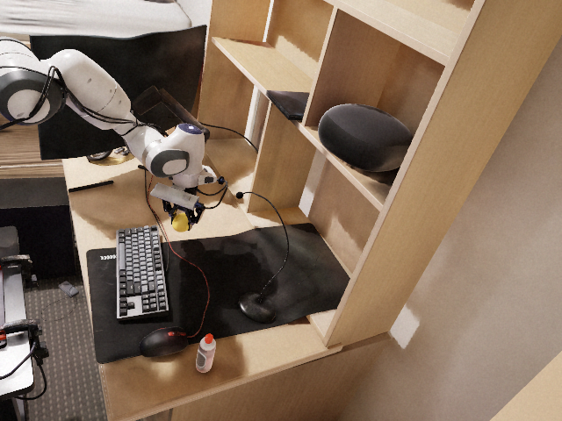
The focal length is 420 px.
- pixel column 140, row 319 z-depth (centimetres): 111.7
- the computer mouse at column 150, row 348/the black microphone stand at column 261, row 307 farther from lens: black microphone stand
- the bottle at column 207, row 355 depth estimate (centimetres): 99.2
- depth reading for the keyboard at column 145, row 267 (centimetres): 122.6
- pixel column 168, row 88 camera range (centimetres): 156.2
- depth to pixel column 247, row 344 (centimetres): 113.4
